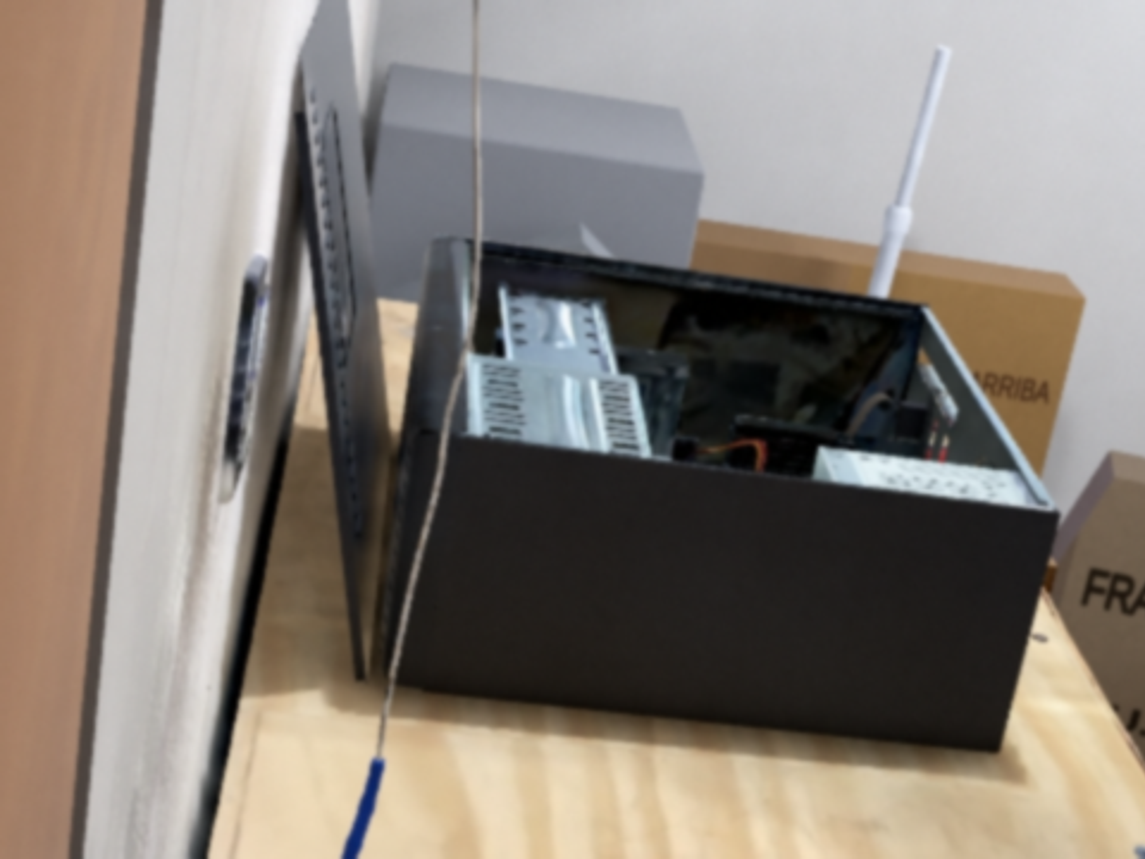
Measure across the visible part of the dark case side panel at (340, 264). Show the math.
Physical span ≈ 39.8 cm
Endpoints: (316, 9), (374, 605)
Apparent span = √((374 − 316)² + (605 − 9)²) = 599 px
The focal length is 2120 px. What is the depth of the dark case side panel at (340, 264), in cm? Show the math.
Distance = focal length × physical span / apparent span = 2120 × 39.8 / 599 = 140.9 cm
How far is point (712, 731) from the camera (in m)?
1.361
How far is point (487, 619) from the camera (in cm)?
132.2
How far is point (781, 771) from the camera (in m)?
1.328
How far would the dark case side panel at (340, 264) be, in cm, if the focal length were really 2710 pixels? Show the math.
Distance = focal length × physical span / apparent span = 2710 × 39.8 / 599 = 180.1 cm
